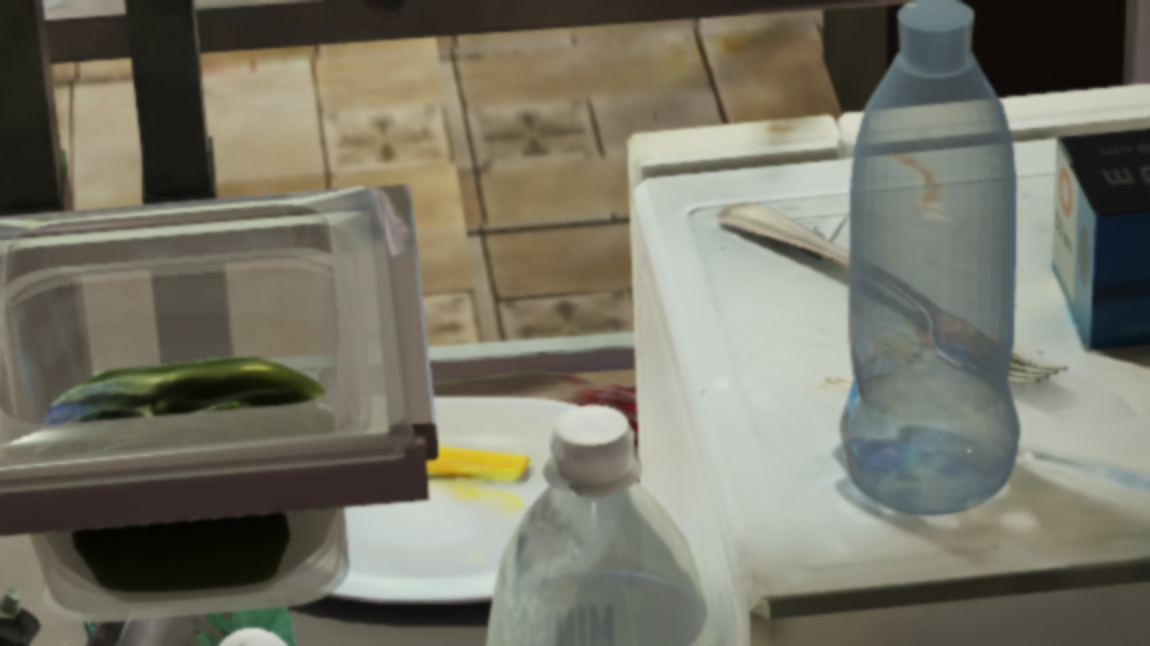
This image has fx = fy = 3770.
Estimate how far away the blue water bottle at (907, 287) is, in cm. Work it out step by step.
Physical size ≈ 6.3 cm
Edge pixels: (848, 287), (1016, 287)
Apparent size = 1016 - 848 = 168 px
Distance from the camera = focal length * physical size / apparent size = 3770 * 6.3 / 168 = 141.4 cm
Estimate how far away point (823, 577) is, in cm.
144.9
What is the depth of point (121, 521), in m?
1.355
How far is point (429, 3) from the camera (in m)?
2.753
